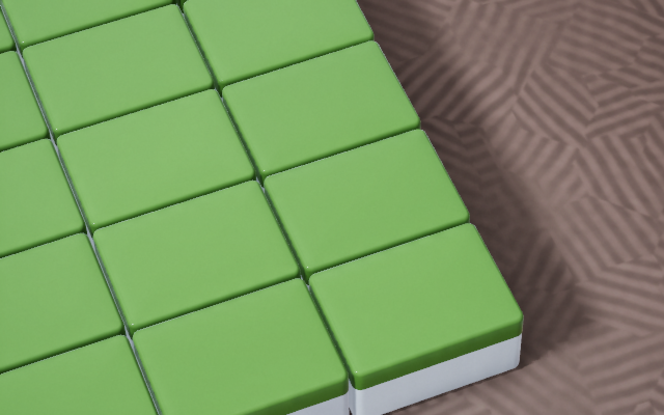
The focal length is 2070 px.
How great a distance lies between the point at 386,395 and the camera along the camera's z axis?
0.558m

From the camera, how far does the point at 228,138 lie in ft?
1.951

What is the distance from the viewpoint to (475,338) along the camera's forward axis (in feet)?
1.814

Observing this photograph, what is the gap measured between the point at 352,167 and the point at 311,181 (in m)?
0.012

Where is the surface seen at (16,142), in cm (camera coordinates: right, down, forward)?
(-9.1, -1.9, 59.6)

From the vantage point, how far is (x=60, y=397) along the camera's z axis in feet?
1.779

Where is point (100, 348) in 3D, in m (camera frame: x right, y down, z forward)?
(-0.062, 0.038, 0.552)

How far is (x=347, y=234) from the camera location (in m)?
0.573

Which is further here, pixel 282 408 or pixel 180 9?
pixel 180 9

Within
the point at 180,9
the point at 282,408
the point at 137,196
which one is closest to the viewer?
the point at 282,408

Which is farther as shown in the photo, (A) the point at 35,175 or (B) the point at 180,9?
(B) the point at 180,9

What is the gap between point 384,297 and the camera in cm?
56.0

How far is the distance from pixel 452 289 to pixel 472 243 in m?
0.017

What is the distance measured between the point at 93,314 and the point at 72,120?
6.9cm

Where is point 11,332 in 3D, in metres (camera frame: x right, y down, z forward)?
(-0.086, 0.034, 0.555)

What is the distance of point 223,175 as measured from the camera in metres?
0.586

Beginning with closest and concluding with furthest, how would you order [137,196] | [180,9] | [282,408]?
[282,408] → [137,196] → [180,9]

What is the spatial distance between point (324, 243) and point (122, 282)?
2.22 inches

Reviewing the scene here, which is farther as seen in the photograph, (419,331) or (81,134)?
(81,134)

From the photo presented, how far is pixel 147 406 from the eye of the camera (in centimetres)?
54.0

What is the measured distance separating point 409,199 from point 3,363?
12.1 centimetres

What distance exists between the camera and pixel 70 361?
0.549m

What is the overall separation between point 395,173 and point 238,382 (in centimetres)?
8.1
